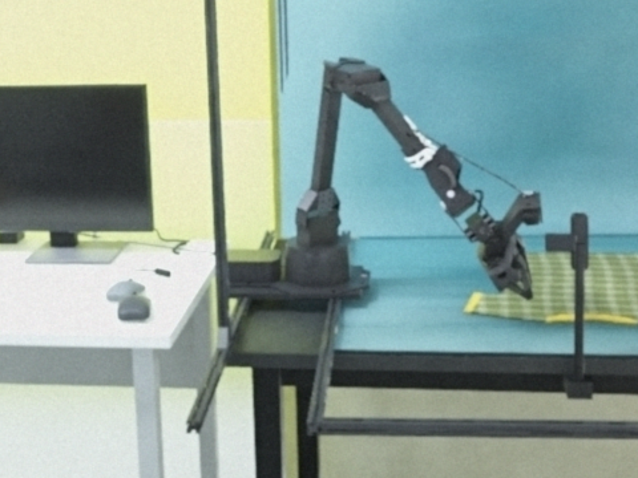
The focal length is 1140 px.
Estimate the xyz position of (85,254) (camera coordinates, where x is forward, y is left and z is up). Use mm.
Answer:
(2519, 519, -34)

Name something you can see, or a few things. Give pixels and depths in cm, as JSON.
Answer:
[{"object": "screen", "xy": [76, 177], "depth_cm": 249.7}]

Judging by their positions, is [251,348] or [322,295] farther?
[322,295]

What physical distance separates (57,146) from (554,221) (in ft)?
3.68

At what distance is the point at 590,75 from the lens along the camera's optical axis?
249.3cm

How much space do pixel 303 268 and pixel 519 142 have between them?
661 mm

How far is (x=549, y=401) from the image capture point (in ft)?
9.62

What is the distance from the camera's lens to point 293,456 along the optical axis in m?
3.04

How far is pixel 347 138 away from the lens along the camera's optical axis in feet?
8.46

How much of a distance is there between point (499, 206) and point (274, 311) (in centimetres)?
67.5

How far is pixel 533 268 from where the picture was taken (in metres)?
2.37

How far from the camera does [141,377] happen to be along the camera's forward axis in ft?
6.94

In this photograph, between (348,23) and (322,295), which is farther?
(348,23)

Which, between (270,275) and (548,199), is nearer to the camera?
(270,275)

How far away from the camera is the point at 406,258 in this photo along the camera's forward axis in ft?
8.13

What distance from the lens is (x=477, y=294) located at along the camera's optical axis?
2215mm

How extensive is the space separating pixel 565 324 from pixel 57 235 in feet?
3.80

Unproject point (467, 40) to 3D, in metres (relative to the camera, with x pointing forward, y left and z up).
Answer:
(2.495, -0.328, 0.440)
